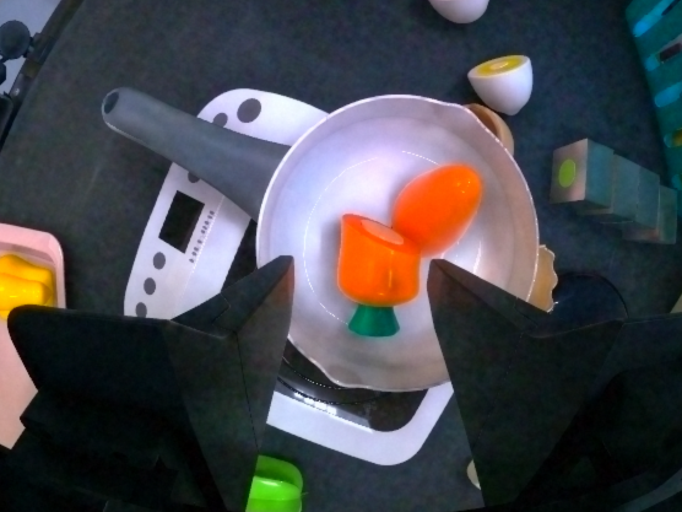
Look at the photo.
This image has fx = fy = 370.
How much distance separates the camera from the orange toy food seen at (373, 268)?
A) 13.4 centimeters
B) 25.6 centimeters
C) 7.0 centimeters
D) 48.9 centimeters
A) 13.4 centimeters
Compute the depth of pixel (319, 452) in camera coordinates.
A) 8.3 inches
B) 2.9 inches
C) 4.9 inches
A) 8.3 inches
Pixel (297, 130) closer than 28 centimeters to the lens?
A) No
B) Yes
B) Yes
